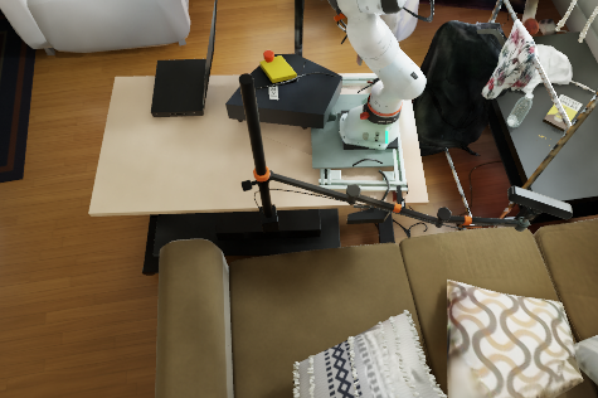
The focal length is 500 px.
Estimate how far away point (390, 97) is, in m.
1.589
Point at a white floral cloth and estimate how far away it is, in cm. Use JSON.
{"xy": [523, 49], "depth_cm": 195.6}
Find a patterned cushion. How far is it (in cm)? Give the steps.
Pixel: (518, 338)
Opposite edges: (447, 348), (573, 348)
Apparent size = 573 - 447 = 126 px
Actual size ≈ 40.7 cm
Distance from the camera = focal length × actual size / apparent size = 500 × 40.7 / 126 = 161.5 cm
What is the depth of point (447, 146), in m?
2.603
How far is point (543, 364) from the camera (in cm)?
155.9
